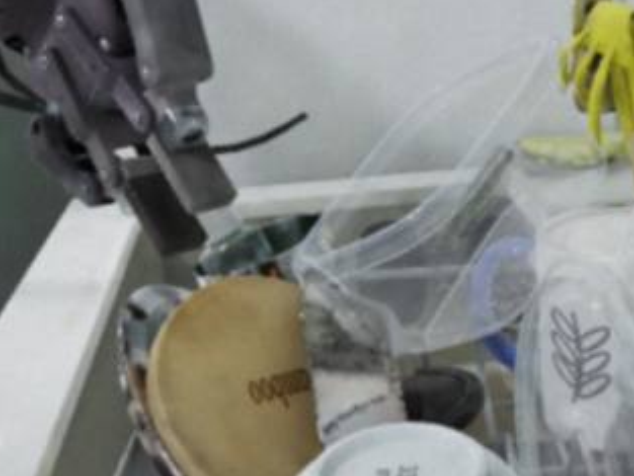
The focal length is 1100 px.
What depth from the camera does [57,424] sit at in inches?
28.62

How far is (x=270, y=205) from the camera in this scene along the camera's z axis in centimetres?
121.3

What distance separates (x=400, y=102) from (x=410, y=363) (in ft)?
2.641

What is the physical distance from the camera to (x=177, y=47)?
0.426 metres

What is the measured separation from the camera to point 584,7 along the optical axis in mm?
994

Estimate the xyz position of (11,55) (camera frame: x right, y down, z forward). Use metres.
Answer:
(-0.346, -0.207, 1.268)

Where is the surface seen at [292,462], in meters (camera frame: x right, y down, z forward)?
(-0.008, 0.079, 0.390)

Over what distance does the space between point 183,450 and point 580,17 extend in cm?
73.7

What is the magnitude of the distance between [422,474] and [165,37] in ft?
0.647

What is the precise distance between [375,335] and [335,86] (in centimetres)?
85.0

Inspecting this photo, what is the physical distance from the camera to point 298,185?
1.261 metres

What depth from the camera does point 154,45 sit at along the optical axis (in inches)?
16.52

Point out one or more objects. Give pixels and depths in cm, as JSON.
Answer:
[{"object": "clear container", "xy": [446, 207], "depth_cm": 41.8}]

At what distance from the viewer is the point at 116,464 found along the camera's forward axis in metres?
0.921

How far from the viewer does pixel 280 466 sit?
38.7 cm

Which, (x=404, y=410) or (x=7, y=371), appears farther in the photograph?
(x=7, y=371)
